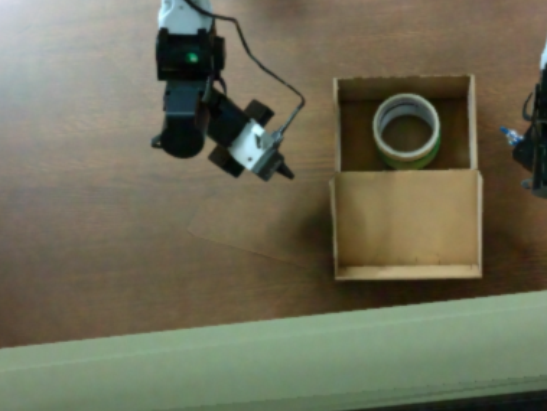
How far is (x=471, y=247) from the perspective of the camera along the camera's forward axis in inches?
93.38

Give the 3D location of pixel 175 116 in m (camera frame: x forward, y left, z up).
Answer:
(2.183, 0.122, 0.112)

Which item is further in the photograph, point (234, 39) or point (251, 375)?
point (234, 39)

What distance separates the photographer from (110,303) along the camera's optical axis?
244.2cm

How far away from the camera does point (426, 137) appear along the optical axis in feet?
8.077

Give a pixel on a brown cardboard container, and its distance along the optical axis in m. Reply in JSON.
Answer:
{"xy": [370, 208], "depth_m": 2.367}

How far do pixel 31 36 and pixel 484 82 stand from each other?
65.7cm

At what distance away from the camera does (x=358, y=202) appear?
2.367 m

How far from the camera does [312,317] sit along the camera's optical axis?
1076 mm

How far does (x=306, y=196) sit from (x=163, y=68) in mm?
338

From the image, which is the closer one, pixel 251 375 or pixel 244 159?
pixel 251 375

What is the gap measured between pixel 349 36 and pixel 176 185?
327mm

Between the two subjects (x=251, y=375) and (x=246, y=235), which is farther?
(x=246, y=235)

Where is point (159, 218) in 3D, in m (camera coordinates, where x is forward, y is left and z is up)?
(2.464, 0.160, -0.018)

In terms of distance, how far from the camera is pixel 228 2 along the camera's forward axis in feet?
8.299

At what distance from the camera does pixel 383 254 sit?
93.77 inches

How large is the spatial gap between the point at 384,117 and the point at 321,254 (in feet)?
0.688

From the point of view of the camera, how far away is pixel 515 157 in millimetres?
2254
